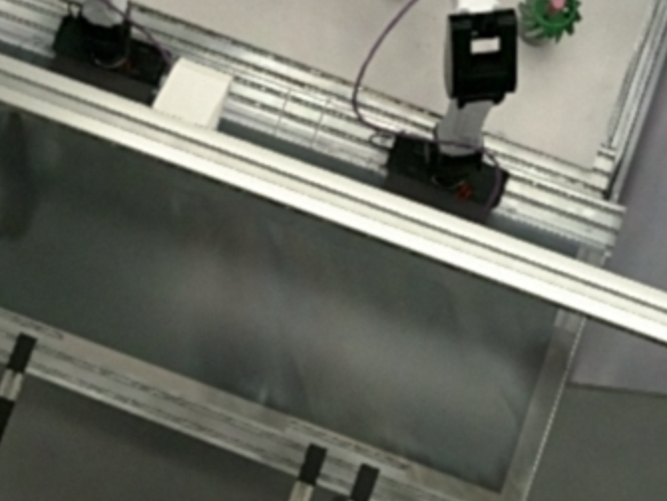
Estimate depth: pixel (391, 96). No need to be exact.
2.1 meters

Can you tell me whether pixel (60, 255) or pixel (235, 158) is closer to the camera?
Pixel (235, 158)

Estimate the camera's range to pixel (227, 38). No need to be exact.
2.1 meters

